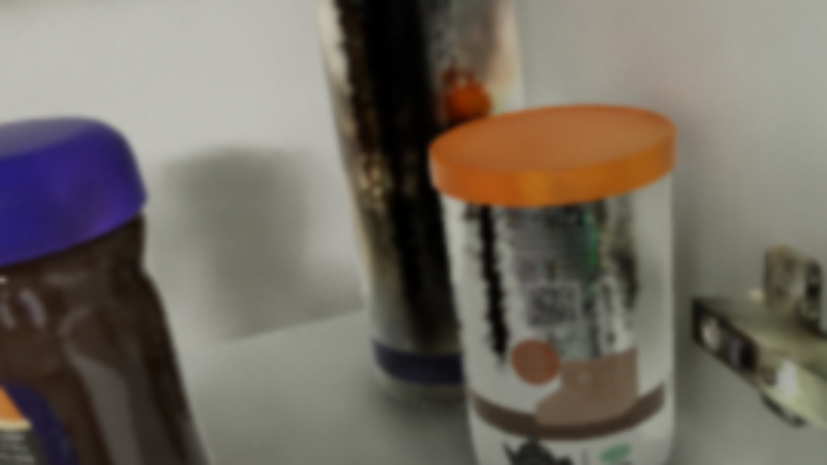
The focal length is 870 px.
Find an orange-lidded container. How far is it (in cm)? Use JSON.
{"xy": [574, 270], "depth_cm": 25.1}
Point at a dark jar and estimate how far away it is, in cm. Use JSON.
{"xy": [62, 365], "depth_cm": 21.2}
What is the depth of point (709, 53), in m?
0.250
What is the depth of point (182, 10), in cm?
36.9
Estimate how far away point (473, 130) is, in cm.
29.1
